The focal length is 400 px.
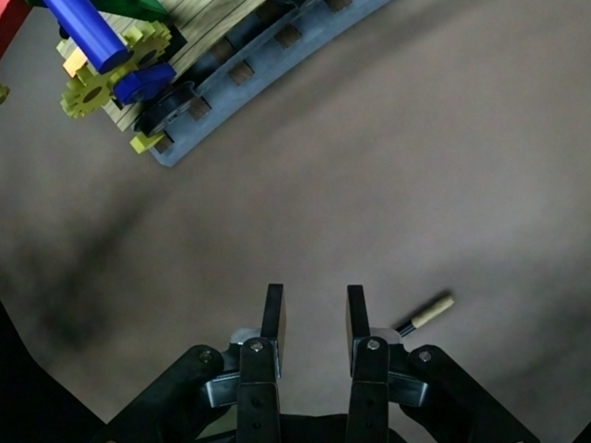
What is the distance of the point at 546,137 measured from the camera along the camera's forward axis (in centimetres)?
27.5

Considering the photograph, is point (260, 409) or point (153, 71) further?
point (153, 71)

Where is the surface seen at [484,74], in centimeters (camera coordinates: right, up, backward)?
(13.9, 11.2, -26.6)

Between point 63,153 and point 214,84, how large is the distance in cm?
17.9

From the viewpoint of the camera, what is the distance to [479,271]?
0.334 metres

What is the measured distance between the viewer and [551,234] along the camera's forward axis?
1.007 feet

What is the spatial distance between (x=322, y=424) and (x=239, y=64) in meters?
0.251

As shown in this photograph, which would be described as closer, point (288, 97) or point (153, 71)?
point (153, 71)

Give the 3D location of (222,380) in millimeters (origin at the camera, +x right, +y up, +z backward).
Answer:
(-26, -55, -131)

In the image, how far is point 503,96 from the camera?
270 mm

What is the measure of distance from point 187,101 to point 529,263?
1.034 feet

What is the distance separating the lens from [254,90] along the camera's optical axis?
11.64 inches

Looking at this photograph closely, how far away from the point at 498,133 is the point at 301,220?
6.98 inches

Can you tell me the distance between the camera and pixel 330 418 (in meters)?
0.110

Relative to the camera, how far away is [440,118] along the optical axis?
28.7 cm

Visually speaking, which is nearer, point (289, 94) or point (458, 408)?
point (458, 408)

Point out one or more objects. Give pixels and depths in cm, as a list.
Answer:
- blue cylinder [93,27]: 10.7 cm
- wooden rod [427,315]: 35.0 cm
- beam [4,0]: 10.2 cm

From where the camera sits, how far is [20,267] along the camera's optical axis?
16.84 inches
